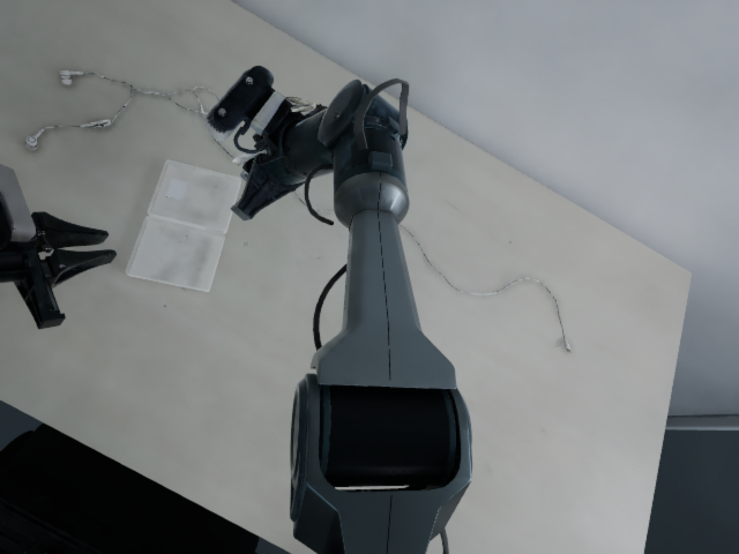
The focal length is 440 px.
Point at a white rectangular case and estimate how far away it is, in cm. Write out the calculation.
Location: (201, 199)
Edge pixels: (166, 283), (201, 167)
Span in pixels = √((201 − 166)² + (283 − 167)²) = 121 px
Physical span ≈ 18.2 cm
Depth = focal length × physical span / span in pixels = 440 × 18.2 / 121 = 66.2 cm
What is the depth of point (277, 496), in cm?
55.2
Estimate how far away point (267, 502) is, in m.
0.547
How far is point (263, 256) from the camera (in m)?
0.644
